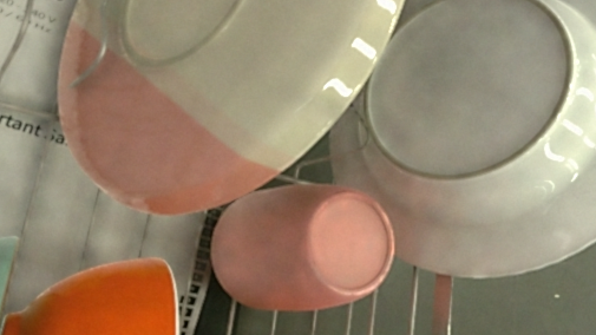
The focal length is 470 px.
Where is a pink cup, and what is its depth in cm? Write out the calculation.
Pixel: (260, 238)
Edge pixels: (302, 184), (302, 309)
Size in pixels = 309 - 184 = 125 px
Physical size ≈ 6.5 cm
Distance = focal length · physical size / size in pixels = 470 · 6.5 / 125 = 24.4 cm
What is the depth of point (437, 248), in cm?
28.0
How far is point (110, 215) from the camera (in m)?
0.283
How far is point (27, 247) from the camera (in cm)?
26.0
